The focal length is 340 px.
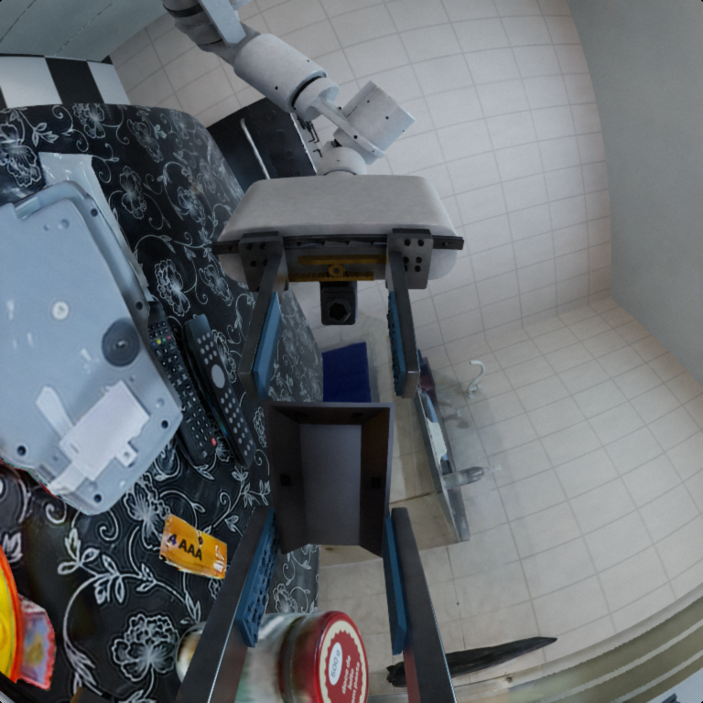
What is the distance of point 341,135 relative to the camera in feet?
1.063

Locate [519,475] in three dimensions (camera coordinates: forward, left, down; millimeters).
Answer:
(1462, -823, 608)

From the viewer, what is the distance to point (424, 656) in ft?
0.187

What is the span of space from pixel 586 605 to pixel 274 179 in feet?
5.346

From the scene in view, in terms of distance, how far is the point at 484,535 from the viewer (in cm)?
130.3

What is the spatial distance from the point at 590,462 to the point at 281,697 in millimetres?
1735

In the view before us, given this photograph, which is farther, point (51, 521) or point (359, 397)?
point (359, 397)

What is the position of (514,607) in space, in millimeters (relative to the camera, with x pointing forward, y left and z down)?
(993, -657, 1029)

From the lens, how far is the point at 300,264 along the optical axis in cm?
21.1

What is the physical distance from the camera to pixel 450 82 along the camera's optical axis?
134.9cm

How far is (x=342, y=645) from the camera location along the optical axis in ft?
0.599

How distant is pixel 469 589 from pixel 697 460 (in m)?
1.296

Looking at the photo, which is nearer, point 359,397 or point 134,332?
point 134,332

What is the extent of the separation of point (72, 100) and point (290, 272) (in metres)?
1.746

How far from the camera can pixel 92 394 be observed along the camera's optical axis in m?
0.160

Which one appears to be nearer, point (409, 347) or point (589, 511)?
point (409, 347)

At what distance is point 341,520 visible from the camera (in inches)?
4.77
